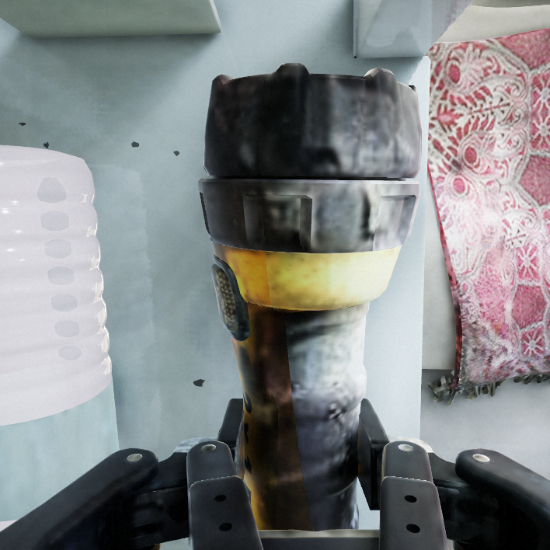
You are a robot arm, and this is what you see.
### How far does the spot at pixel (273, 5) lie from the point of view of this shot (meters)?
The camera is 0.177 m from the spot at pixel (273, 5).

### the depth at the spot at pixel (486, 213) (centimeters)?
Depth: 37.7 cm.

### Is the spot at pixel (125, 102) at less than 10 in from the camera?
Yep

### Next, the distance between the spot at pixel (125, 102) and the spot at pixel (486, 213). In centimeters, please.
They're about 32.4 cm apart.

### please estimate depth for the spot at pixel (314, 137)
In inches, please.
Estimated at 3.9 in.

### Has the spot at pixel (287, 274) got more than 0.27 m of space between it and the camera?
Nope

